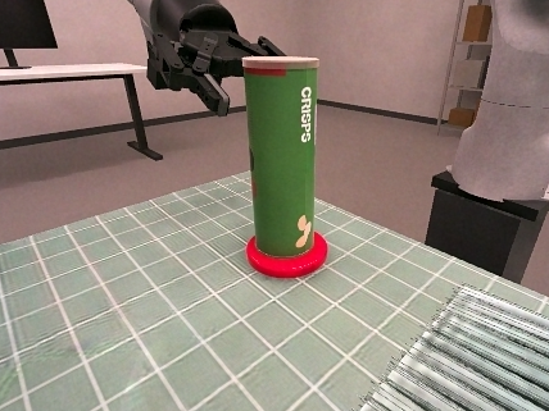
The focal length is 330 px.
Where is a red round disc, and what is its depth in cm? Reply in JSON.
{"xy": [282, 265], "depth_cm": 35.7}
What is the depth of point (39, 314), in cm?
31.0
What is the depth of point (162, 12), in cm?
35.3
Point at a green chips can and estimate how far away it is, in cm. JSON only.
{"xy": [295, 97], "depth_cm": 29.2}
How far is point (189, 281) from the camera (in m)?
0.355
